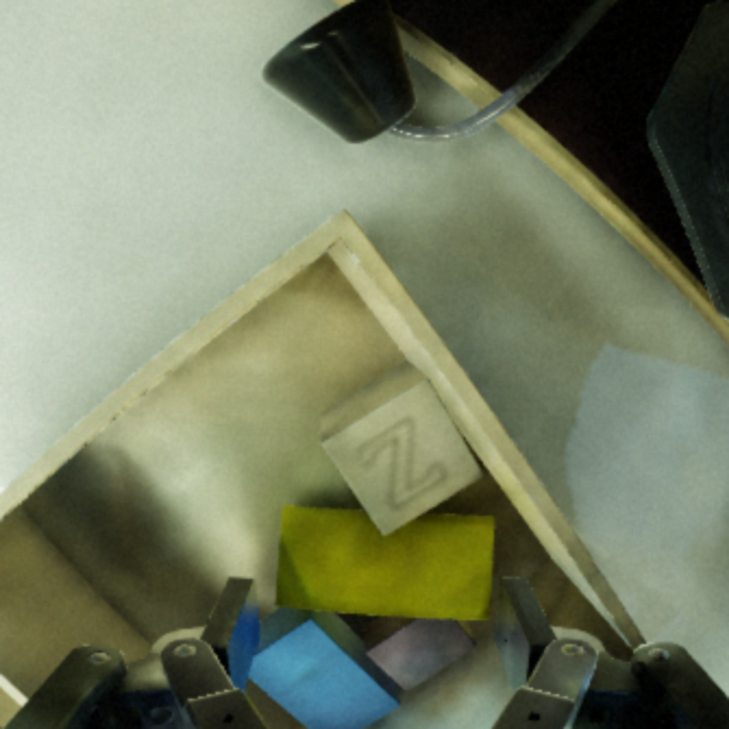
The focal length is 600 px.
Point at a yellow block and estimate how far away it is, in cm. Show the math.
Pixel: (329, 549)
Endpoints: (278, 557), (491, 569)
Apparent size = sqrt((491 - 278)**2 + (569 - 557)**2) = 213 px
Physical size ~ 5.9 cm
Distance from the camera = focal length * physical size / apparent size = 600 * 5.9 / 213 = 16.6 cm
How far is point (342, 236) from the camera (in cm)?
10.3
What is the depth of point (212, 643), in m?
0.124
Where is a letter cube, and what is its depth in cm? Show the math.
Pixel: (416, 451)
Endpoints: (343, 480), (450, 415)
Apparent size = sqrt((450 - 343)**2 + (480 - 415)**2) = 125 px
Physical size ~ 3.0 cm
Distance from the camera = focal length * physical size / apparent size = 600 * 3.0 / 125 = 14.4 cm
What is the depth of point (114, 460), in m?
0.163
